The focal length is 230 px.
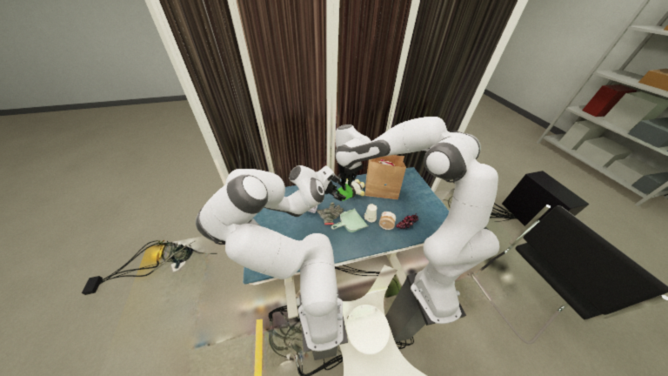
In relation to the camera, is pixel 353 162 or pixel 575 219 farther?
pixel 575 219

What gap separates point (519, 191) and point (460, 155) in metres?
2.100

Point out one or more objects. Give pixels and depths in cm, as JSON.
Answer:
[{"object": "brown paper bag", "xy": [392, 189], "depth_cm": 135.6}, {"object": "light green dustpan", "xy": [349, 216], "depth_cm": 131.0}, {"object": "grey knitted glove", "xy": [325, 213], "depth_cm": 130.0}]

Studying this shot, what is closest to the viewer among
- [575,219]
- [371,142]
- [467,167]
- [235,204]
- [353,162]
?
[235,204]

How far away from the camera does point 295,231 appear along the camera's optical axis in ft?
4.053

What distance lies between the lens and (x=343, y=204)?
138.0 centimetres

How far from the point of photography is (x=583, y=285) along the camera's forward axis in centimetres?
111.8

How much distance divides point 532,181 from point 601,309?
4.123 ft

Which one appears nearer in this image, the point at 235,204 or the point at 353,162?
the point at 235,204

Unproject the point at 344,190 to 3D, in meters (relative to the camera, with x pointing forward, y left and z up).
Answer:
(1.188, -0.053, -0.011)

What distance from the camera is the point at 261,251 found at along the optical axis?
536 mm

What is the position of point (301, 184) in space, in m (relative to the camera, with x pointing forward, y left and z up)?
(0.904, 0.131, 0.012)

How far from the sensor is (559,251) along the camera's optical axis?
1.188 metres

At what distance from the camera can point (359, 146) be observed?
845 mm

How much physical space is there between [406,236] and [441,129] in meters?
0.696

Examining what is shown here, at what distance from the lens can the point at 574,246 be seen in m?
1.122

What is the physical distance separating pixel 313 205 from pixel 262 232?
0.379 m

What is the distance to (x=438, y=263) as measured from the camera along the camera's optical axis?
0.734m
